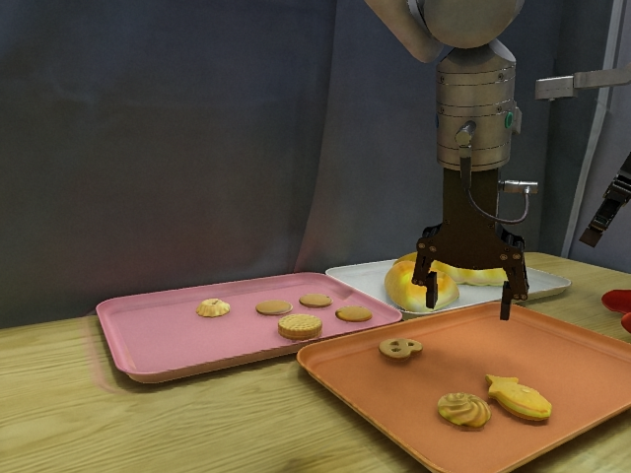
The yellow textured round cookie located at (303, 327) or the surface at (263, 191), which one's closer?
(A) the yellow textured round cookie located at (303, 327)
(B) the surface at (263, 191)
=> (A) the yellow textured round cookie located at (303, 327)
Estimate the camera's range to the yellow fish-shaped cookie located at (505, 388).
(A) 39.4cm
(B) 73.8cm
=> (A) 39.4cm
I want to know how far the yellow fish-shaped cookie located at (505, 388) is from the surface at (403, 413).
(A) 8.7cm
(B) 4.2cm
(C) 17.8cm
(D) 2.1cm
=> (A) 8.7cm
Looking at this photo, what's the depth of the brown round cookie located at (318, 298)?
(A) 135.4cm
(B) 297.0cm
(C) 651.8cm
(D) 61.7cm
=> (D) 61.7cm
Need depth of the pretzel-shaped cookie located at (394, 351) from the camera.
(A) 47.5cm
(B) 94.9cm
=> (A) 47.5cm
